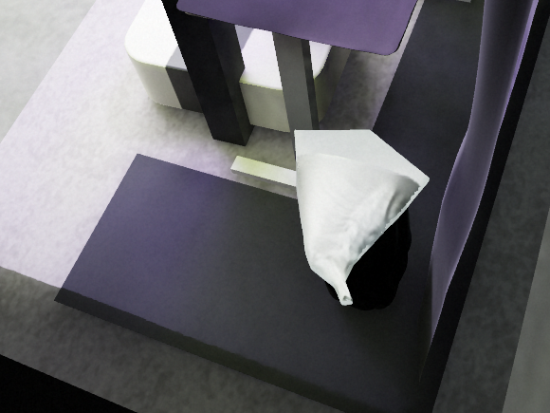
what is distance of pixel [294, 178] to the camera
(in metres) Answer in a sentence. That's 2.36 m.
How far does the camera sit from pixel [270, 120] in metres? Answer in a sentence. Pixel [270, 120] sits about 2.41 m away.
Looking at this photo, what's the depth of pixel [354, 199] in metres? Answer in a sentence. I'd say 1.57 m.
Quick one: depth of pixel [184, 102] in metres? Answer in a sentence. It's roughly 2.51 m from the lens.
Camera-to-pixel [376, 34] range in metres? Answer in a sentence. I'd estimate 1.55 m.
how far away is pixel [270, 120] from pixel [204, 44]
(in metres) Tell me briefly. About 0.47 m apart.
